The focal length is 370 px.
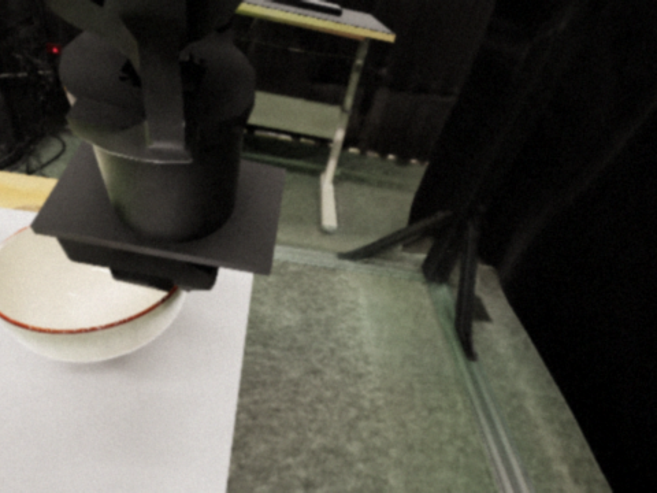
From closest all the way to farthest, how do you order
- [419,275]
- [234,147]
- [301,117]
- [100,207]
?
1. [234,147]
2. [100,207]
3. [419,275]
4. [301,117]

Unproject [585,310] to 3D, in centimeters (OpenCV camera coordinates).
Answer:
(63.2, 15.8, 95.7)

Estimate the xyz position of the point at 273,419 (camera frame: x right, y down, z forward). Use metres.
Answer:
(-0.136, 0.414, 0.871)

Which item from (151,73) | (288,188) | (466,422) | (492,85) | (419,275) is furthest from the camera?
(288,188)

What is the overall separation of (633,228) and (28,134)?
2088 millimetres

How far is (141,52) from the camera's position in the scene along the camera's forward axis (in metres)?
0.07

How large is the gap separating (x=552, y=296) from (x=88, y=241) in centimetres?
114.2

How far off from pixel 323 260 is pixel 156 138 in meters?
1.26

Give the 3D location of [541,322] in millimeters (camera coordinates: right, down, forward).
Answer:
(590, 213, 1070)

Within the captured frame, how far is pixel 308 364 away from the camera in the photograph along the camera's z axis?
1.01 m

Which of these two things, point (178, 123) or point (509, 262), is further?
point (509, 262)

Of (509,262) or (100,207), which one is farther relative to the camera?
(509,262)

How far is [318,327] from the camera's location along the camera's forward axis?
1.13m

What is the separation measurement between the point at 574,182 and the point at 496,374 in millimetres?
611

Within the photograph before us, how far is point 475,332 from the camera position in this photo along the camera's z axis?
1277 mm

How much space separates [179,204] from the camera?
0.14m

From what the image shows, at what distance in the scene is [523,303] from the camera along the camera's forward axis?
3.761 feet

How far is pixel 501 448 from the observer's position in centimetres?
94.1

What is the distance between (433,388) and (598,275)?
1.659ft

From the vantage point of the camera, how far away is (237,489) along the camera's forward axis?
0.74 metres

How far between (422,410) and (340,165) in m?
1.43

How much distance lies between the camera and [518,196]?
1.31m

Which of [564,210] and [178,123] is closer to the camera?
[178,123]
